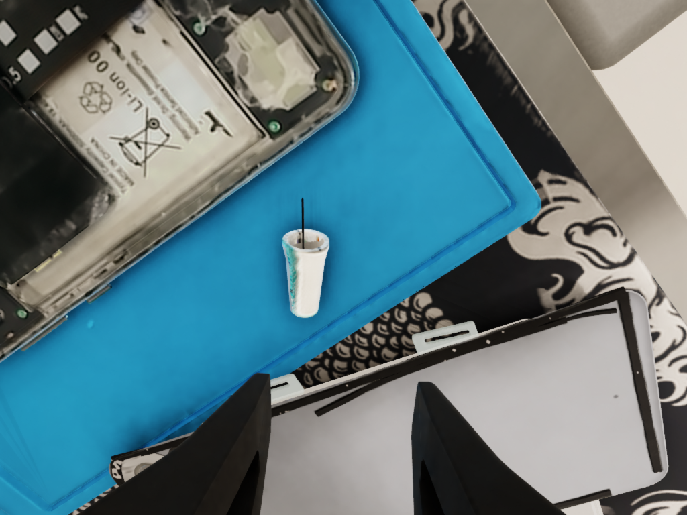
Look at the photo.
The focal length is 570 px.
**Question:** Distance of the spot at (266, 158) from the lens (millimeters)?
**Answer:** 136 millimeters

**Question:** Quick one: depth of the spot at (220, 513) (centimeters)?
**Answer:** 7.6 centimeters

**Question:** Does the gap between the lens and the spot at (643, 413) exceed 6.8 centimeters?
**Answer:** yes

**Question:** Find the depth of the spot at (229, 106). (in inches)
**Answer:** 5.1 inches

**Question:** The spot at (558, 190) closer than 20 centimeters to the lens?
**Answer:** yes

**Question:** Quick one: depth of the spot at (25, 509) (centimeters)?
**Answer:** 19.5 centimeters

